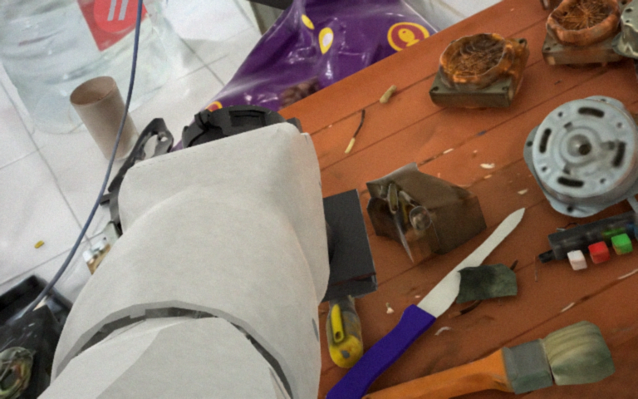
- Estimate the true distance between the copper stator coil at [473, 68] and the purple handled knife at [362, 379].
- 13.9 in
- What is the distance between the camera and the copper stator coil at [473, 68]?
- 45.4 in
- Please tell me the depth of the orange paint brush at [570, 365] as seen from the camera.
- 34.1 in
- What's the camera depth reading for the purple handled knife at [362, 379]?
- 36.8 in
- Pick the nearer of the light grey motor housing at [586, 176] and the point at [383, 16].
- the light grey motor housing at [586, 176]
- What is the distance between the camera and the point at [243, 305]?
- 18.3 in
- Guess how far the brown angular block at [395, 211] is from the lens.
- 40.6 in
- For this image, determine the depth of the point at [454, 190].
- 40.3 in
